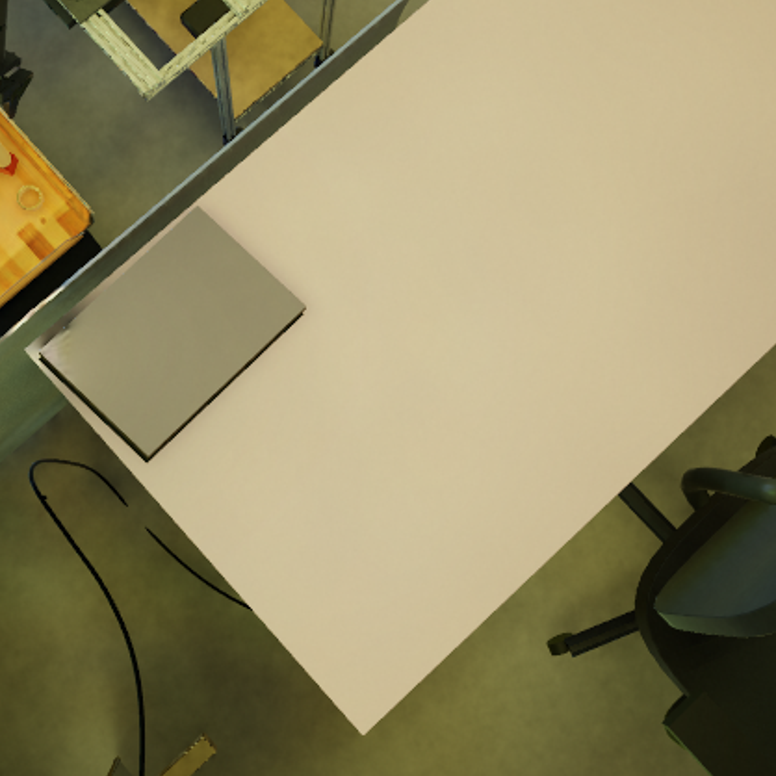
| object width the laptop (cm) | 21 |
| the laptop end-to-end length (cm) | 31 |
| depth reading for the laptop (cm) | 142 |
